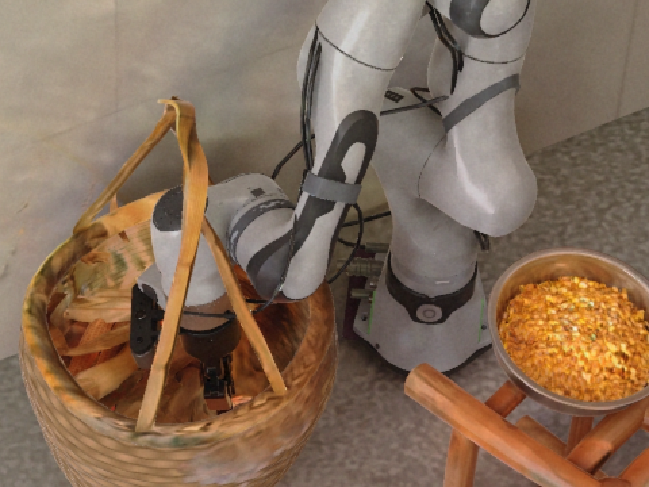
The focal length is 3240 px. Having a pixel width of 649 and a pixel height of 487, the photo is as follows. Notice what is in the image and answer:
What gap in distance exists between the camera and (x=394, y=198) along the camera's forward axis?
4.092 metres

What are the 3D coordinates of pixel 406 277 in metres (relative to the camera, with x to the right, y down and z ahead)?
(0.105, 0.044, 4.170)

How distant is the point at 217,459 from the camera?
151.51 inches

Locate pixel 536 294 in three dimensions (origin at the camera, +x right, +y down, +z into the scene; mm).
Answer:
(253, 61, 3877)

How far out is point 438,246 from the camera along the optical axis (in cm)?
411.5

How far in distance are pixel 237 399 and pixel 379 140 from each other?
37.5 centimetres

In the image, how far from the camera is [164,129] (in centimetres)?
383.4

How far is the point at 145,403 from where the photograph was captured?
3.801 m

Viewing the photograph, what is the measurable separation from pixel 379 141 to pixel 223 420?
1.463 ft

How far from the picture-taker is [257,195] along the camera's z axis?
12.722ft

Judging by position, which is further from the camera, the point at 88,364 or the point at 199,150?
the point at 88,364

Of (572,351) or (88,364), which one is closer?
(572,351)

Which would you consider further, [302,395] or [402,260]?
[402,260]

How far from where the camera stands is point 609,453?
379.1cm

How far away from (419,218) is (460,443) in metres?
0.388

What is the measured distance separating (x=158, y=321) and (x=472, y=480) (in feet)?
1.442

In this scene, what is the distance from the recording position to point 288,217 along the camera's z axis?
3.852 metres

